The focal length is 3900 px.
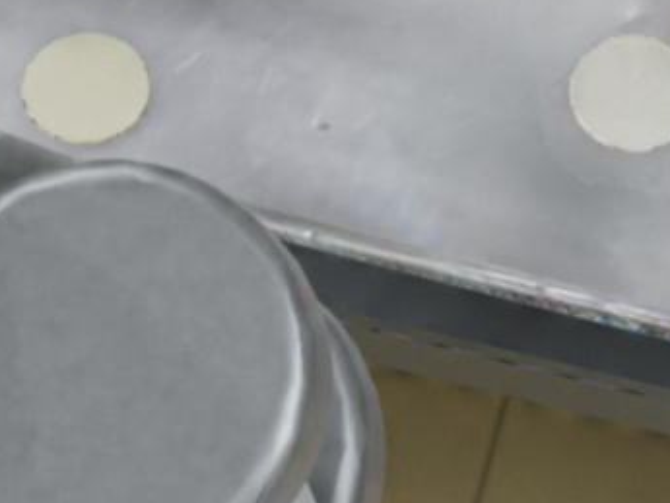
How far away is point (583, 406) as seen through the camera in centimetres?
205.2

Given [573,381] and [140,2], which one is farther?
[573,381]

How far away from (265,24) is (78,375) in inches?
19.54

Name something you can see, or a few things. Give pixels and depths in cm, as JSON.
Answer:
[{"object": "round cream dough wrapper", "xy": [86, 78], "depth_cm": 135.3}]

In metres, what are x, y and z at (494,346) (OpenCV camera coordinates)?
(0.083, 0.049, 2.022)

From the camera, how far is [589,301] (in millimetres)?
1288

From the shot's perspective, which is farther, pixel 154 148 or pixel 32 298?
pixel 154 148

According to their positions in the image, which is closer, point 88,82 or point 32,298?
point 32,298

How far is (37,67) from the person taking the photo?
4.446ft

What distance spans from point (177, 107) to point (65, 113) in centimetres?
3.9

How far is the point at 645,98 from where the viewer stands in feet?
4.426

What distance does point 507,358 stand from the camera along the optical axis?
203.0 cm

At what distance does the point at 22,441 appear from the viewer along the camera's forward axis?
34.72 inches

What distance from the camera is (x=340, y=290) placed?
2.037 metres

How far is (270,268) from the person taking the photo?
880mm

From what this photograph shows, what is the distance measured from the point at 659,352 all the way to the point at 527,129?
2.260 feet

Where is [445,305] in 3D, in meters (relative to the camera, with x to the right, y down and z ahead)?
(0.058, 0.028, 2.033)

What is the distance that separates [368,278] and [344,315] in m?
0.023
